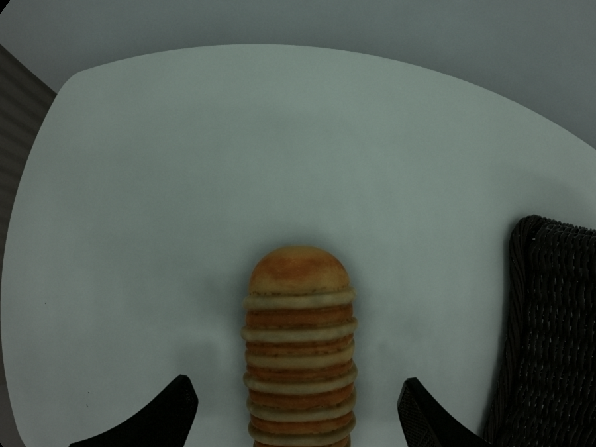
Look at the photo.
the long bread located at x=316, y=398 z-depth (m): 0.11
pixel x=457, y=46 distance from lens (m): 0.16
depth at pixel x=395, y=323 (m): 0.15
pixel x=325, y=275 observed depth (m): 0.13
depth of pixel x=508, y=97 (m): 0.19
